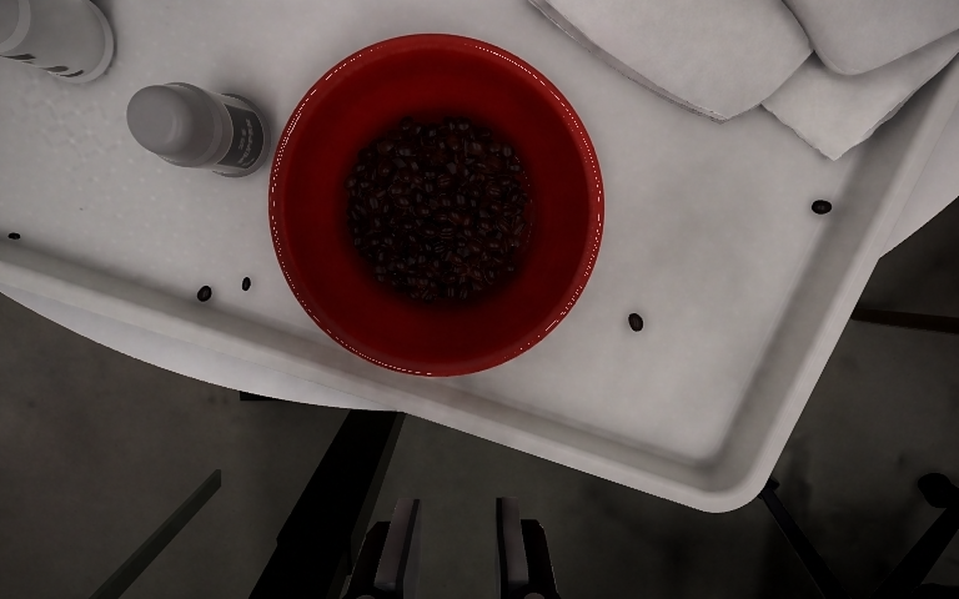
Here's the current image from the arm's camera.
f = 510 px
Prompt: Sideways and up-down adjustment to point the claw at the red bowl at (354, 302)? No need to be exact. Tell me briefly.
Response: About 0.06 m to the left and 0.04 m up.

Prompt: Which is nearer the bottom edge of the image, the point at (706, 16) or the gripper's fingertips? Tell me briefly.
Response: The gripper's fingertips are nearer the bottom of the image than the point at (706, 16).

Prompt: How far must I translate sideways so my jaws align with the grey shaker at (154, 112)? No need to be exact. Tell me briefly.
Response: Roughly 0.13 m to the left.

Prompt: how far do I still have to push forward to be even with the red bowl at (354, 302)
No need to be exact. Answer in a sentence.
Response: The red bowl at (354, 302) is 0.13 m ahead.

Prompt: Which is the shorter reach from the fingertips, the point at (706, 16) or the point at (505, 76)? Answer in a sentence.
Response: It's the point at (505, 76).

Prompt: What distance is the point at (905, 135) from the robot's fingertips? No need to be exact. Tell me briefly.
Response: 0.30 m, roughly.

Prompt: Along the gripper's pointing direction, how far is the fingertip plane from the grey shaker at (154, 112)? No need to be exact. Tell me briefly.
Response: Estimated 0.09 m.

